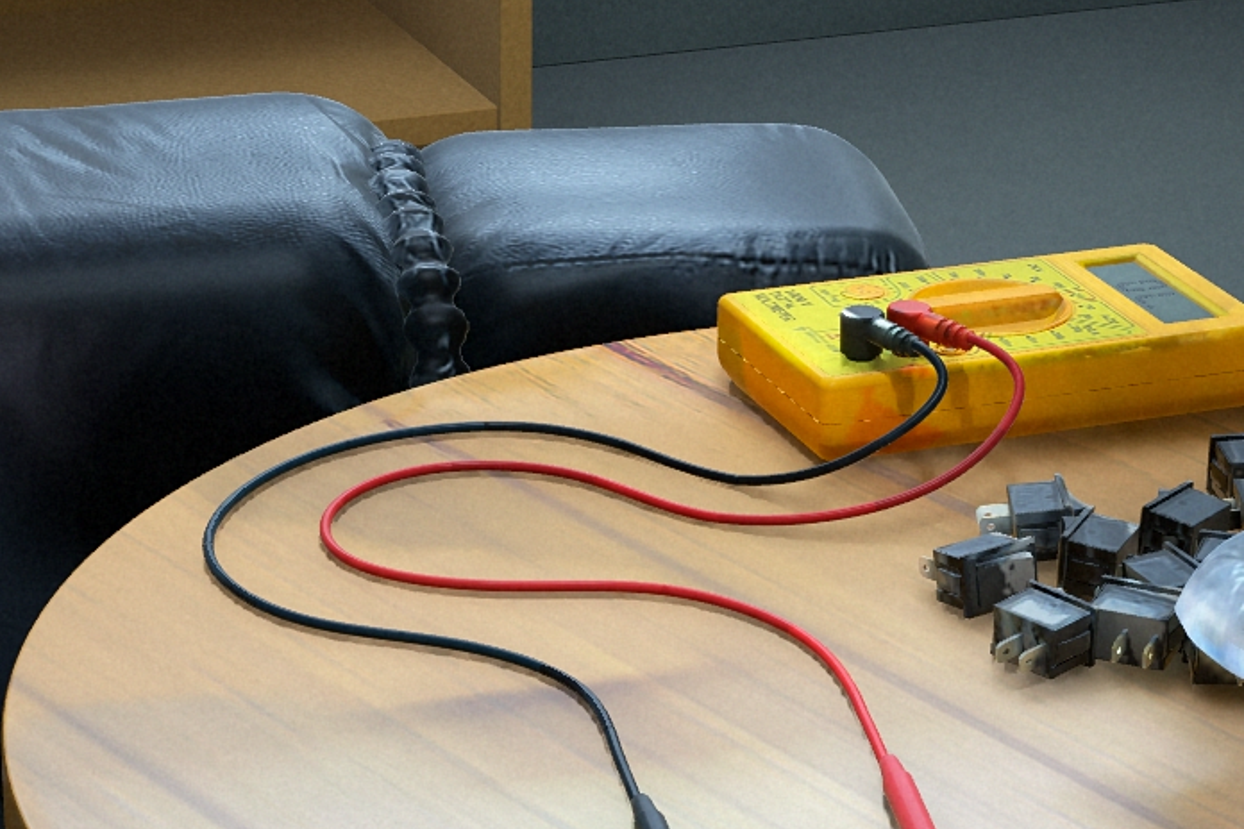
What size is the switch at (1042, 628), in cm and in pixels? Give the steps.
Actual span ≈ 2.3 cm
Endpoints: (994, 624), (1097, 634)
Span in pixels = √((1097 - 994)² + (634 - 624)²) = 103 px
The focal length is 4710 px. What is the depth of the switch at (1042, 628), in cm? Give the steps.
Depth = focal length · actual span / span in pixels = 4710 · 2.3 / 103 = 105.2 cm
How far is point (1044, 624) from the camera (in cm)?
101.5
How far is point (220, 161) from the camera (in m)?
1.270
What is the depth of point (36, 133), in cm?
129.3
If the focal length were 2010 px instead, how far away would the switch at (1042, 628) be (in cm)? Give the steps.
Depth = focal length · actual span / span in pixels = 2010 · 2.3 / 103 = 44.9 cm
